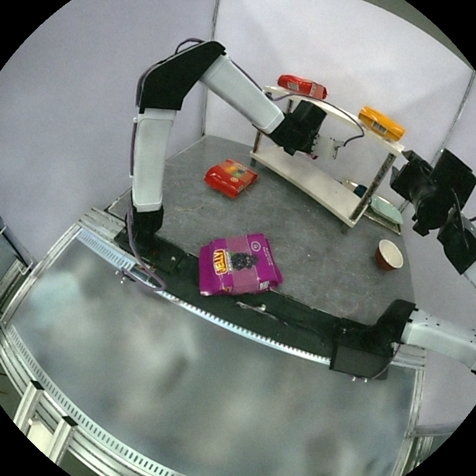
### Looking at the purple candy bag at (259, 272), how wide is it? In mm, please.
About 185 millimeters.

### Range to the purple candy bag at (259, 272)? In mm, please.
It's about 432 millimeters away.

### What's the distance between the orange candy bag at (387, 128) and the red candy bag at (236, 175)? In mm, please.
approx 504 millimeters

